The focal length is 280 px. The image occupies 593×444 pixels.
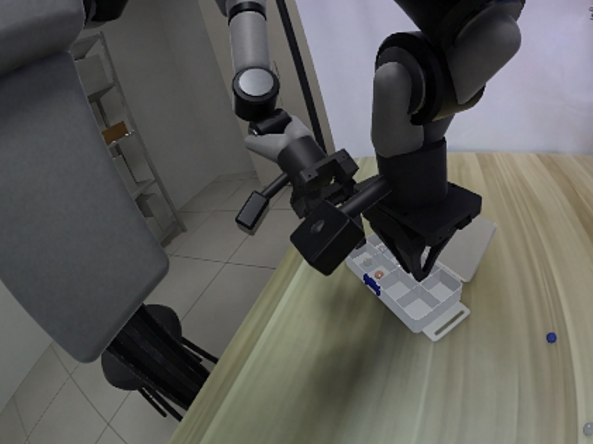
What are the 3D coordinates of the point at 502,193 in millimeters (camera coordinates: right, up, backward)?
(317, 44, -349)

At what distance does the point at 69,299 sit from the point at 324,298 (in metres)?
0.265

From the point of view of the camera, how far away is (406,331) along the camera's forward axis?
23.4 centimetres

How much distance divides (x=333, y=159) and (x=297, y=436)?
10.60 inches

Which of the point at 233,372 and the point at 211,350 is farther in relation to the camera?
the point at 211,350

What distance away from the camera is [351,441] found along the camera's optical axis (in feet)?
0.543

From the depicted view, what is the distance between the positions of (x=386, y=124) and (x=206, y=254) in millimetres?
1879

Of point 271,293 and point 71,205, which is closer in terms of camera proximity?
point 71,205

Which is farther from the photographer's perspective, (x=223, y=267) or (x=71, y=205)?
(x=223, y=267)

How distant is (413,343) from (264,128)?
304 mm

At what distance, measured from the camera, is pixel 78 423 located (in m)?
0.880

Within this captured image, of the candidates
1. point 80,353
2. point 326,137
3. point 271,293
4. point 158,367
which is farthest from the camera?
point 326,137

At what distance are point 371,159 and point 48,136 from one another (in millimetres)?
559

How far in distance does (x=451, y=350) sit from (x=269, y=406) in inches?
6.62

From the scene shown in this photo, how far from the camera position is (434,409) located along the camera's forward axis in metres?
0.165

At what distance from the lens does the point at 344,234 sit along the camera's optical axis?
0.181m

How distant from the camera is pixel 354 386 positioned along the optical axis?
0.206 m

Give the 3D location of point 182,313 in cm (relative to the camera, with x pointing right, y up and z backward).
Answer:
(-64.9, -51.4, -143.8)

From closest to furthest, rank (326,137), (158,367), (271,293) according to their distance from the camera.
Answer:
(271,293)
(158,367)
(326,137)

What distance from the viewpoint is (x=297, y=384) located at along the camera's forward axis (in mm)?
224

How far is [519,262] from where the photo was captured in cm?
24.3

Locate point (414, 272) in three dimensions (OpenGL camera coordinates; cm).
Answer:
(11.0, -4.8, -24.3)

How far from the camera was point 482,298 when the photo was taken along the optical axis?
0.230 m
